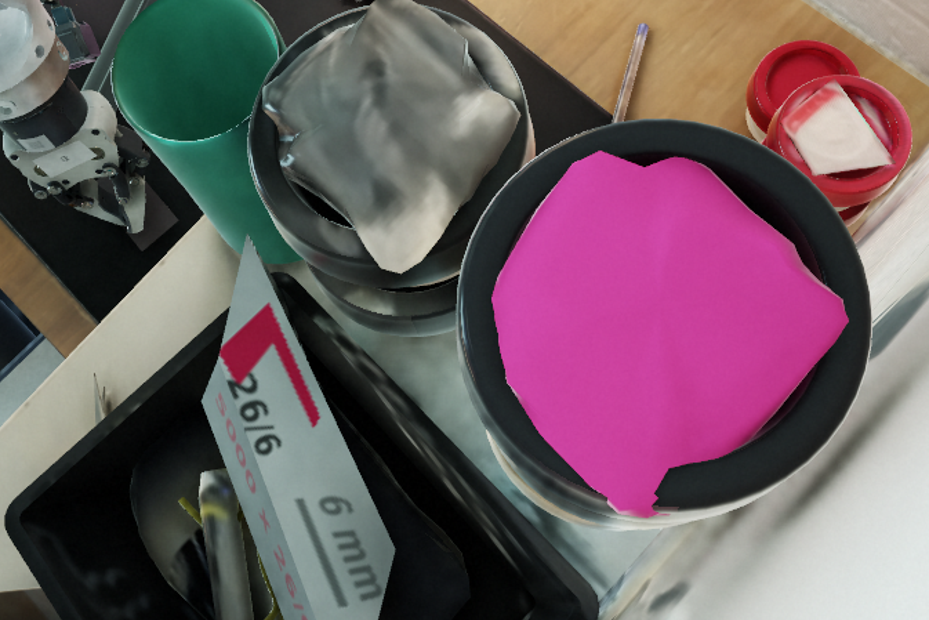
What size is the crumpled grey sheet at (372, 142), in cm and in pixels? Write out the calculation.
True size ≈ 5.5 cm
Opposite edges: (320, 197), (467, 45)
Apparent size = √((467 - 320)² + (197 - 45)²) = 211 px
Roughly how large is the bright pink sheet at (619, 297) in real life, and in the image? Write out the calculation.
True size ≈ 5.5 cm
Opposite edges: (533, 216), (759, 429)
Apparent size = √((759 - 533)² + (429 - 216)²) = 311 px
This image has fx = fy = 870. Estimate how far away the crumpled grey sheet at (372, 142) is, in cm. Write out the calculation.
Depth = focal length × true size / apparent size = 870 × 5.5 / 211 = 22.7 cm
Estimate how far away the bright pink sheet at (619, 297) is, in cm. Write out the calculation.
Depth = focal length × true size / apparent size = 870 × 5.5 / 311 = 15.4 cm
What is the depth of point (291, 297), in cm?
27.8
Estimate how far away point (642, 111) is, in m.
0.69
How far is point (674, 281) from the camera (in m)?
0.16
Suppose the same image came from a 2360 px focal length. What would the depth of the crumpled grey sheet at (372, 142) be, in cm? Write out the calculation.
Depth = focal length × true size / apparent size = 2360 × 5.5 / 211 = 61.5 cm
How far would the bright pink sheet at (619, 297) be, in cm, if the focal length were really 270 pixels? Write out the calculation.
Depth = focal length × true size / apparent size = 270 × 5.5 / 311 = 4.8 cm
